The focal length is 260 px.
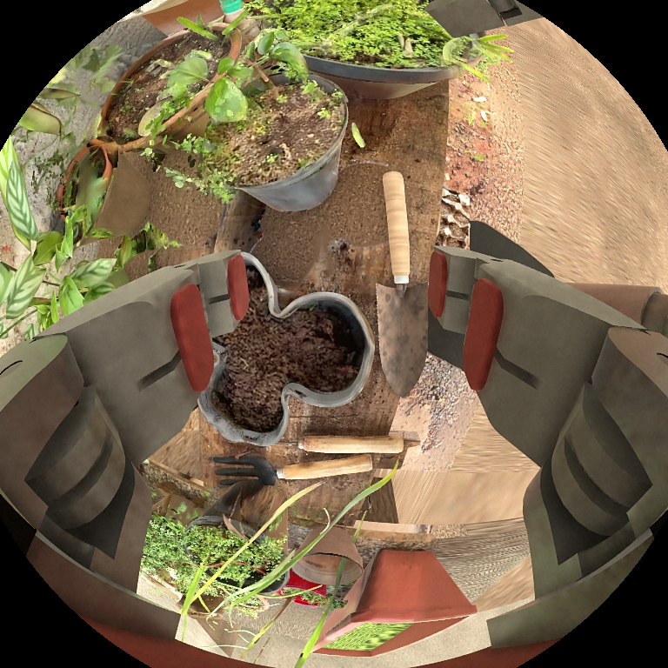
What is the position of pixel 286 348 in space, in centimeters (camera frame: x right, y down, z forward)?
(-4.8, 1.5, 26.3)

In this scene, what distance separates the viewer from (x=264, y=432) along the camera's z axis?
28.2 centimetres

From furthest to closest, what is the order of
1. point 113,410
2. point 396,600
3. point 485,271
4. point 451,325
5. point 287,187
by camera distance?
point 396,600
point 287,187
point 451,325
point 485,271
point 113,410

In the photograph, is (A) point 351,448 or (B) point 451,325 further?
(A) point 351,448

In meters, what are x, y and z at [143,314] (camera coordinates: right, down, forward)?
(-0.042, -0.004, 0.047)

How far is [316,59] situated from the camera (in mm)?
148

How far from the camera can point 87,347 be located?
3.5 centimetres

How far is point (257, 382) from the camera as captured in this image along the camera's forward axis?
272 mm

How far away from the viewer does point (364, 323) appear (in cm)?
23.9

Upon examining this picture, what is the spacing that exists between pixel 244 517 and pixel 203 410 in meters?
0.148

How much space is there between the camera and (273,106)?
0.178 meters

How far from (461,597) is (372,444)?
322 millimetres

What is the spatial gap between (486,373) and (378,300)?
229 mm

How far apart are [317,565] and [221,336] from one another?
0.415 meters

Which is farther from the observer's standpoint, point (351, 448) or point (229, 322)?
point (351, 448)

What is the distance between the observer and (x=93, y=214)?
220 millimetres

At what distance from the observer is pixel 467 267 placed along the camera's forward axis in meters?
0.097
